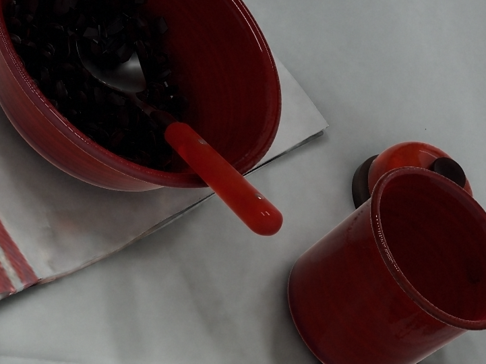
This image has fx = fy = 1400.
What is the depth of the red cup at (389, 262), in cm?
68.7
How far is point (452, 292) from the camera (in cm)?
73.1
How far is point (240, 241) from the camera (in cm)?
72.2
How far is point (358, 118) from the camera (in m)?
0.837
